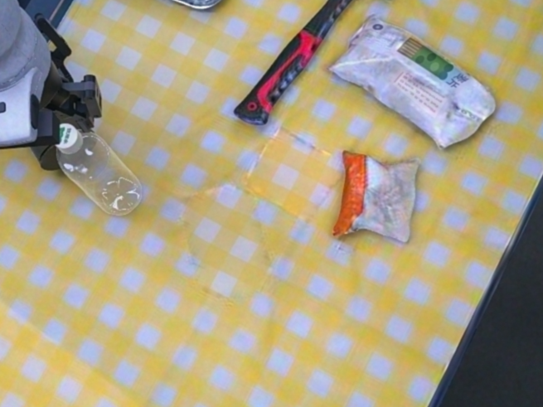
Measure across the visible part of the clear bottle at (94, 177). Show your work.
Real span ≈ 5.9 cm
Edge pixels: (82, 189), (118, 157)
Apparent span = √((118 − 82)² + (189 − 157)²) = 48 px
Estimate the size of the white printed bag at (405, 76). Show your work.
Real span ≈ 21.2 cm
Edge pixels: (350, 37), (478, 128)
Apparent span = √((478 − 350)² + (128 − 37)²) = 157 px
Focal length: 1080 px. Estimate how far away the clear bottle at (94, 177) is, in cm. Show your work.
Depth = focal length × real span ÷ apparent span = 1080 × 5.9 ÷ 48 = 132.8 cm
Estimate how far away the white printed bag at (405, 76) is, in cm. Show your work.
Depth = focal length × real span ÷ apparent span = 1080 × 21.2 ÷ 157 = 145.8 cm
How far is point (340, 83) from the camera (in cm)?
146.0
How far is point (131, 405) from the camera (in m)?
1.358
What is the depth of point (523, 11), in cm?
147.3
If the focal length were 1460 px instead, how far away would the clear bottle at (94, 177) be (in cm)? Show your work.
Depth = focal length × real span ÷ apparent span = 1460 × 5.9 ÷ 48 = 179.5 cm
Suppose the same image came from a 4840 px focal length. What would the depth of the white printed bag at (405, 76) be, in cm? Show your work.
Depth = focal length × real span ÷ apparent span = 4840 × 21.2 ÷ 157 = 653.6 cm
